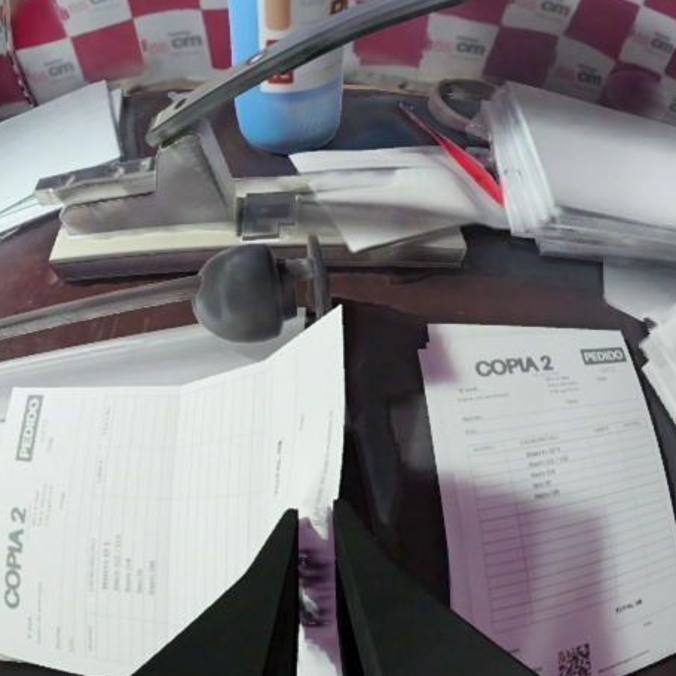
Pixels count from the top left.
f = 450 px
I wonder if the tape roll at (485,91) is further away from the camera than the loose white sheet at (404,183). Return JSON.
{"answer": true}
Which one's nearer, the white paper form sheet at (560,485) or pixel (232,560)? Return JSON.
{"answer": "pixel (232,560)"}
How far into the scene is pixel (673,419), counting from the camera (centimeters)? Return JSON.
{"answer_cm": 23}
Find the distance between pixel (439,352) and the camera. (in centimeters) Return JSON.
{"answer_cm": 24}
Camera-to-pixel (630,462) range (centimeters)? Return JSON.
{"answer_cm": 21}
